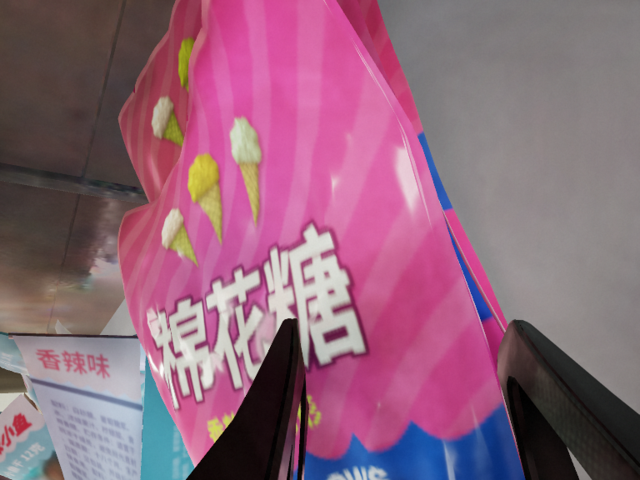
Distance between pixel [612, 475] and the packet located at [89, 372] please
A rough figure will do.
24 cm
How far is pixel [159, 110] to pixel [327, 385]? A rough figure will do.
13 cm
Find the distance between the packet located at [89, 372] and the camera. A rough figure will do.
24 cm
For this image, is pixel [243, 43] less than 20 cm away from the camera?
yes
